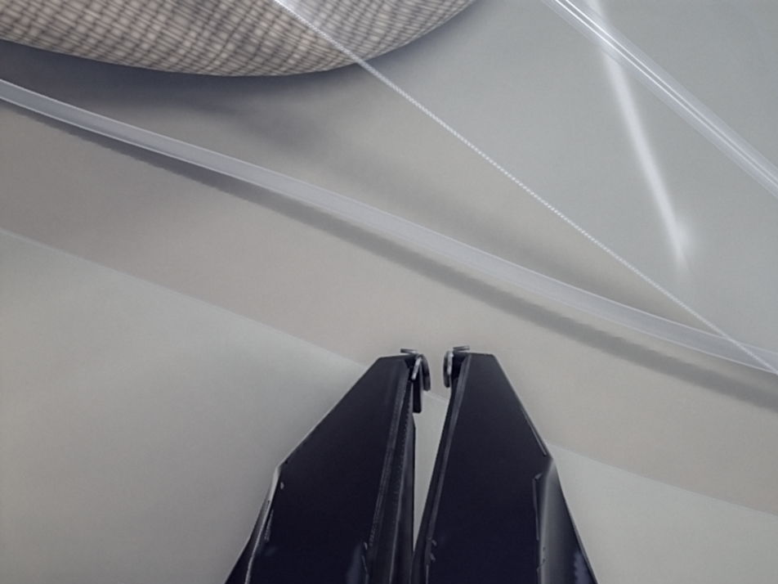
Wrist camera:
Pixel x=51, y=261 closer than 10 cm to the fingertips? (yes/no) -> yes
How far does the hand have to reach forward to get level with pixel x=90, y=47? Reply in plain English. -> Still 3.4 cm.
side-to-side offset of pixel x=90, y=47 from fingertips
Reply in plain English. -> Should be 3.5 cm left.
